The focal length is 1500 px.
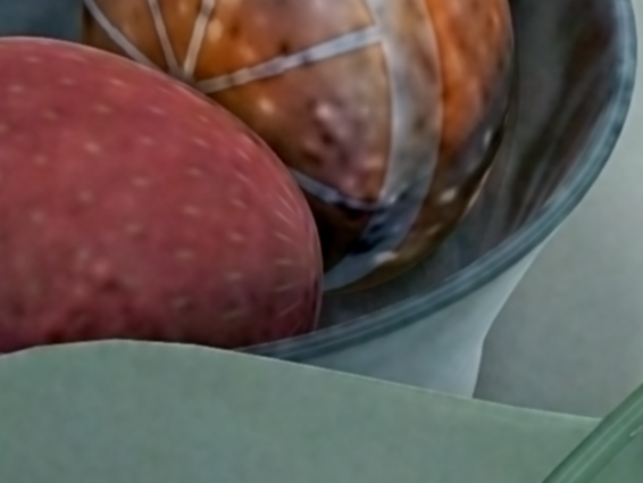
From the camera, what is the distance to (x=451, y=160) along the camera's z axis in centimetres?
17.3

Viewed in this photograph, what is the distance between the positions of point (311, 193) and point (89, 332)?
0.037 meters

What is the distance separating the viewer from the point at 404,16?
166mm

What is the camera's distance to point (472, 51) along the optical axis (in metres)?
0.170

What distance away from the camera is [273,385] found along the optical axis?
6.7 cm

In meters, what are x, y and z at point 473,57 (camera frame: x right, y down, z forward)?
(0.017, -0.020, 0.170)

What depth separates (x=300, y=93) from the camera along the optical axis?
0.168m

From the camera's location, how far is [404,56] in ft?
0.545

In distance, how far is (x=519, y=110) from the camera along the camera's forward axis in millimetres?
182

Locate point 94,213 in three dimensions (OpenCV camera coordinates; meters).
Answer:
(-0.022, -0.003, 0.147)

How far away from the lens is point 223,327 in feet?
0.496

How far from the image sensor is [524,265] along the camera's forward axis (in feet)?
0.473

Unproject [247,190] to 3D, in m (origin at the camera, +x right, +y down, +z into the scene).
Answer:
(-0.008, -0.005, 0.157)

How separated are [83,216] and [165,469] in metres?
0.086

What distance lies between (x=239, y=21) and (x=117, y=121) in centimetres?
2.3
